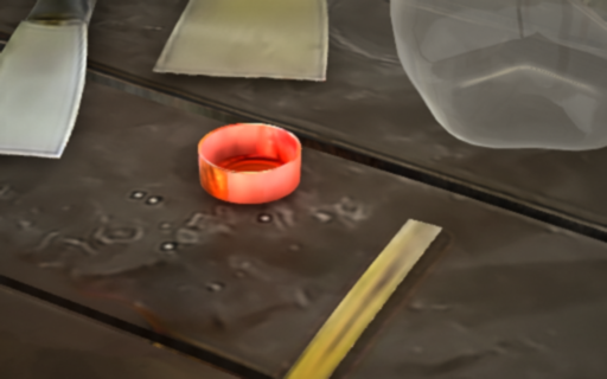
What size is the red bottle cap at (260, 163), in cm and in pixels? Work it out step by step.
Real size ~ 3.0 cm
Opposite edges: (199, 163), (300, 163)
Size in pixels = 300 - 199 = 101 px
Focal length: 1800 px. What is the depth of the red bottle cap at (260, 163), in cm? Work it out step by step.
Distance from the camera = focal length * real size / size in pixels = 1800 * 3.0 / 101 = 53.5 cm
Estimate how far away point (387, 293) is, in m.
0.481
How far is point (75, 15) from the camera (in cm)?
60.7
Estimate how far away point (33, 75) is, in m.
0.578
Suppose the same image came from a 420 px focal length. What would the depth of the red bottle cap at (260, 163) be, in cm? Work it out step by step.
Distance from the camera = focal length * real size / size in pixels = 420 * 3.0 / 101 = 12.5 cm
